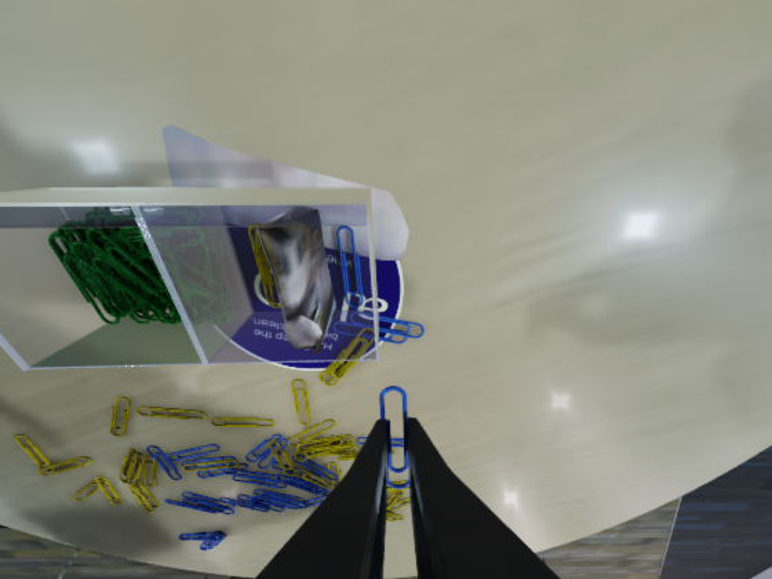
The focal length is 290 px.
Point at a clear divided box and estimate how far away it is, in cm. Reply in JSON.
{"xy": [10, 272], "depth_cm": 12.8}
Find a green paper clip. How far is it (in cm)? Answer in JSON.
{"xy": [50, 241], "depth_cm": 13.7}
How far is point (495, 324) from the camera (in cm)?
19.6
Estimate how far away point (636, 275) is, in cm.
18.1
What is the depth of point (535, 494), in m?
0.310
